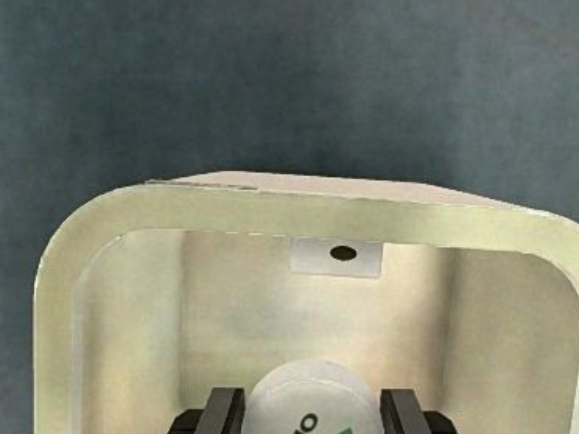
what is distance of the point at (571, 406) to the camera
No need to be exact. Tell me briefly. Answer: About 18 centimetres.
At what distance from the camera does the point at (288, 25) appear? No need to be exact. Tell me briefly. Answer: Estimated at 31 centimetres.
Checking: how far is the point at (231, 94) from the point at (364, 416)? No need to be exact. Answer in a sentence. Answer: I'd say 20 centimetres.
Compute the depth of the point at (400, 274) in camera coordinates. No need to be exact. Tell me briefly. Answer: Somewhere near 32 centimetres.
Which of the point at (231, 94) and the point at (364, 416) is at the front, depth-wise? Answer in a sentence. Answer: The point at (364, 416) is nearer.
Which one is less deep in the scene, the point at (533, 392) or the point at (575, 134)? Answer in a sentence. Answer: The point at (533, 392) is the nearer one.
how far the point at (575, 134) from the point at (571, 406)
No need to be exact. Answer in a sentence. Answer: They're about 16 centimetres apart.
